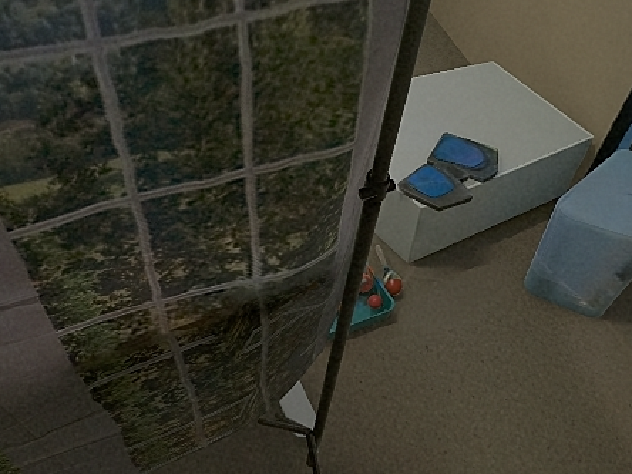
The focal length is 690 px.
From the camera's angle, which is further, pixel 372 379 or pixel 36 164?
pixel 372 379

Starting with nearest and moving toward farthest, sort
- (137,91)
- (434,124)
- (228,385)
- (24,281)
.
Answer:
(137,91) < (24,281) < (228,385) < (434,124)

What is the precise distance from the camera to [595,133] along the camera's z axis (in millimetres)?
2063

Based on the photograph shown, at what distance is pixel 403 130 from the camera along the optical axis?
2024mm

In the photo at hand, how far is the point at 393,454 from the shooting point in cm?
175.6

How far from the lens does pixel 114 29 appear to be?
0.606 meters

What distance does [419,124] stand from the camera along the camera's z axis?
2.040 m

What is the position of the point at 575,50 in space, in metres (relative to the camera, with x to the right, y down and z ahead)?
(0.784, -0.563, 2.037)

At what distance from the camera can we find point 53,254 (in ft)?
2.543

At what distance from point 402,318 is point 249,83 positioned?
1370mm

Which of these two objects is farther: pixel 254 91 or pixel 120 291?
pixel 120 291

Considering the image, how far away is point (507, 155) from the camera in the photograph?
6.495 feet

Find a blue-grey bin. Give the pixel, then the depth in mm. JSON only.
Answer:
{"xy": [595, 245], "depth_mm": 1763}

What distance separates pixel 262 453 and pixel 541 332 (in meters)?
0.867

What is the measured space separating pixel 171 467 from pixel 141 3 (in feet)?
4.550

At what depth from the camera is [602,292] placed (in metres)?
1.894

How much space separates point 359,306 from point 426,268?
0.827 ft

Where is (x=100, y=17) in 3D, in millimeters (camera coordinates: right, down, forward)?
(-179, -183, 593)
